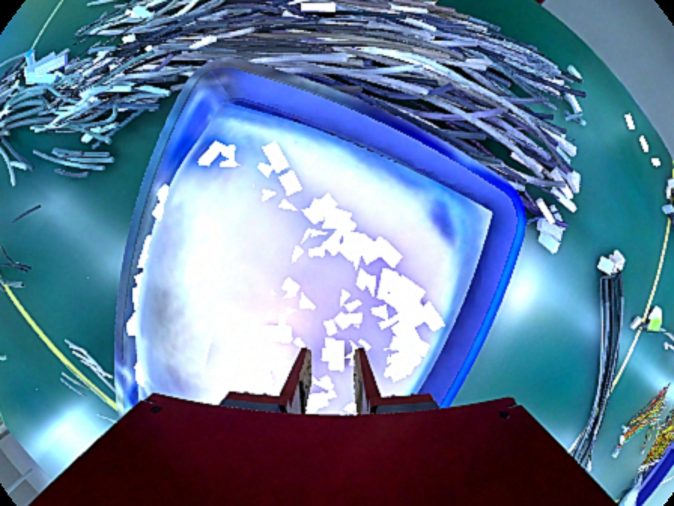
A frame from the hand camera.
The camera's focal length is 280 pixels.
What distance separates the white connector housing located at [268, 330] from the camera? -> It's 172 mm away.
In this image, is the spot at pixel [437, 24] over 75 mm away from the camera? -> yes
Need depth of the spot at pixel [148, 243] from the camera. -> The camera is 174 mm from the spot at pixel [148, 243].
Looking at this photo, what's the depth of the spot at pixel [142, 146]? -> I'd estimate 207 mm.
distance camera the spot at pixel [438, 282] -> Approximately 183 mm.
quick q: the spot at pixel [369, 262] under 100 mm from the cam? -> no
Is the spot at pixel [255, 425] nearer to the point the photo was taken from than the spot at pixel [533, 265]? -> yes
